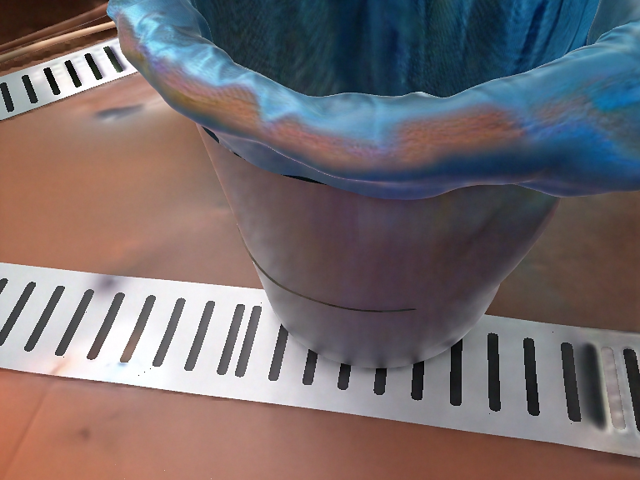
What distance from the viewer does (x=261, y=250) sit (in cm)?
70.0

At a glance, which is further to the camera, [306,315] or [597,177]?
[306,315]

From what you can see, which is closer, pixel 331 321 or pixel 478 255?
pixel 478 255

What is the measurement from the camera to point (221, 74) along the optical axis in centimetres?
43.2

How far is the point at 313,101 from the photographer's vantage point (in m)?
0.413

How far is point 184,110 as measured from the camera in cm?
44.3

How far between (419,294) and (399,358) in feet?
0.623

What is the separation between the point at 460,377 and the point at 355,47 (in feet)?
1.749

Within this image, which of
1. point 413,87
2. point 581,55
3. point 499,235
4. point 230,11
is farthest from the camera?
point 413,87

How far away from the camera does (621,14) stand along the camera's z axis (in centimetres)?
45.0

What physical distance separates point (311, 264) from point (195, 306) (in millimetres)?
384

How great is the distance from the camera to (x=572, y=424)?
0.788 m

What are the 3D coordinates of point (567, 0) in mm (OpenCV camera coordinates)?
(287, -277, 641)

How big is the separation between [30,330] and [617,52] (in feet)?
3.077

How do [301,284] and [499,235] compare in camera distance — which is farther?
[301,284]

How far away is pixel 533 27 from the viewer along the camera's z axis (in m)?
0.709

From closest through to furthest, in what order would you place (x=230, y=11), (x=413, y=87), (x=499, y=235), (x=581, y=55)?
(x=581, y=55), (x=499, y=235), (x=230, y=11), (x=413, y=87)

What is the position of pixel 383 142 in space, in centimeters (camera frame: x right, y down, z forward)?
(4.5, -6.9, 39.1)

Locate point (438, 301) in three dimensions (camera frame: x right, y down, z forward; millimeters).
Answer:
(147, 76, 684)

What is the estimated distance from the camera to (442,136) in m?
0.393

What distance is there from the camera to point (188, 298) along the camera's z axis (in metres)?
0.964

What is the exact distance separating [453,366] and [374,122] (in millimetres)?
568

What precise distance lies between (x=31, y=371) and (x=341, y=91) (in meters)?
0.678
